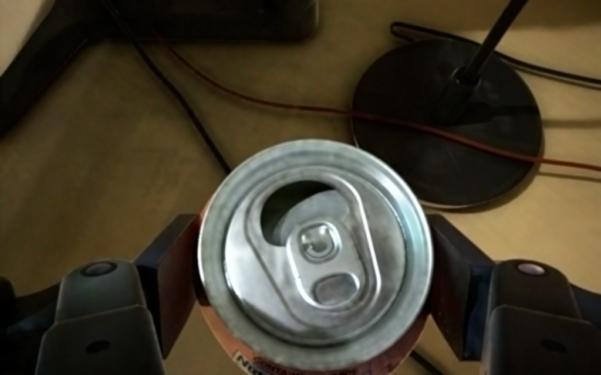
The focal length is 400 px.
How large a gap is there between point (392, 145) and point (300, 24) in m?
0.114

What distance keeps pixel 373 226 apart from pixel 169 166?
21.0cm

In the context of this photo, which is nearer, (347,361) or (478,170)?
(347,361)

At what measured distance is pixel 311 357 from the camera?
86 millimetres

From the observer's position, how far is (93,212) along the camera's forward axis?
0.873 feet

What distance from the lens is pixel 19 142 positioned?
11.21 inches

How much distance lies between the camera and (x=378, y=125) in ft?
0.866

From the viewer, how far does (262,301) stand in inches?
3.55

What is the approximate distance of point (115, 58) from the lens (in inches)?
12.12

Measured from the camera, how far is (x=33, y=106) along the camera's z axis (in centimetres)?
29.4

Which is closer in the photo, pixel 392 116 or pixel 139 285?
pixel 139 285

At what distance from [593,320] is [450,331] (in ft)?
0.096

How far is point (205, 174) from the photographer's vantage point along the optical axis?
0.899 feet

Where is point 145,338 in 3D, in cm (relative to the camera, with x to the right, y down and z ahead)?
(-1.7, 1.7, 4.5)

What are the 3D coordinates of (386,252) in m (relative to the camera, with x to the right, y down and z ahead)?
(0.020, 0.016, 0.096)

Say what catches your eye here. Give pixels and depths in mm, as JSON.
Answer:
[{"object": "pink can", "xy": [316, 254], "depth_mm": 94}, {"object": "black keyboard cable", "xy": [132, 40], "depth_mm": 282}, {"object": "black desk lamp cord", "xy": [583, 78], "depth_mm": 284}, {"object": "thin red cable", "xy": [444, 134], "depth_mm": 255}]

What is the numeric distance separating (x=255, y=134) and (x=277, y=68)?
0.057 metres

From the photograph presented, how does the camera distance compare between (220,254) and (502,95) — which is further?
(502,95)
